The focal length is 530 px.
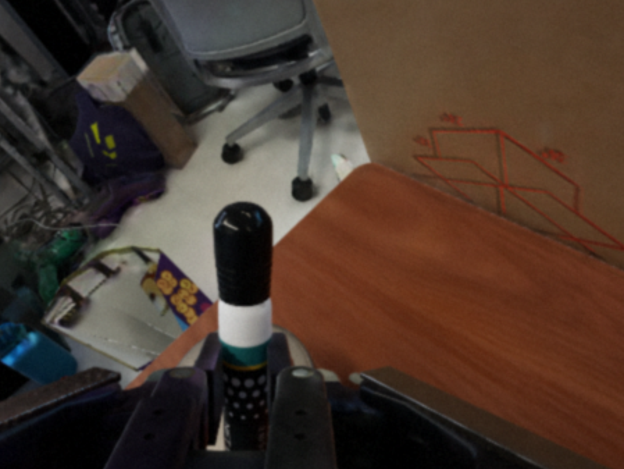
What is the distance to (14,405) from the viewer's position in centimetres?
10.5

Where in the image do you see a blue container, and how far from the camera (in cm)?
[14,351], 137.1 cm

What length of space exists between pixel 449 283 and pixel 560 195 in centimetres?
8.1

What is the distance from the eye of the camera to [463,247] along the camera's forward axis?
0.356 m

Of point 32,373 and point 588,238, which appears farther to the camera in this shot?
point 32,373

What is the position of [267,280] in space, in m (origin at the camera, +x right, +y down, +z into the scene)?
(-0.013, 0.014, 0.154)

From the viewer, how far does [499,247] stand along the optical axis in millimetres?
346

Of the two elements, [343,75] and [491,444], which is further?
[343,75]

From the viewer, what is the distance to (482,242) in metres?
0.352

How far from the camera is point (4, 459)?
0.097 meters

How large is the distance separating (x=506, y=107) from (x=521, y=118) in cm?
1.0

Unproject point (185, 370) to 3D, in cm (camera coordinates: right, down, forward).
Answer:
(-3.2, 3.5, 12.9)

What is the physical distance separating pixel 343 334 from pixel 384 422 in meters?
0.223

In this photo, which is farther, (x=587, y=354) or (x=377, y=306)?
(x=377, y=306)

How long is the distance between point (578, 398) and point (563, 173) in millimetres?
119

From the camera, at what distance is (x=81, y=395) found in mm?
114

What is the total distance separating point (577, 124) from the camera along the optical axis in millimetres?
270

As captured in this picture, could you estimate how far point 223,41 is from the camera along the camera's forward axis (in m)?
1.329
